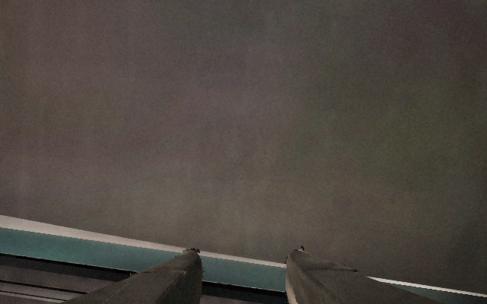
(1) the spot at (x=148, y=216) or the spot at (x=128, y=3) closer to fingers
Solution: The spot at (x=148, y=216).
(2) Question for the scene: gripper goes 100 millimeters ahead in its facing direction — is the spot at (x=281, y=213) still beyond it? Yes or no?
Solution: No.
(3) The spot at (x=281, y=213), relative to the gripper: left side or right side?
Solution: Right.
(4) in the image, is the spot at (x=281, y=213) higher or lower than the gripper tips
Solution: Higher.
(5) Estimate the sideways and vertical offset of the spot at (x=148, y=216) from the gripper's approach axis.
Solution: 41 millimeters left, 19 millimeters down.
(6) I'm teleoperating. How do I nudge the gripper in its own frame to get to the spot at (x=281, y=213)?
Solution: 16 millimeters right, 17 millimeters down, 77 millimeters forward.
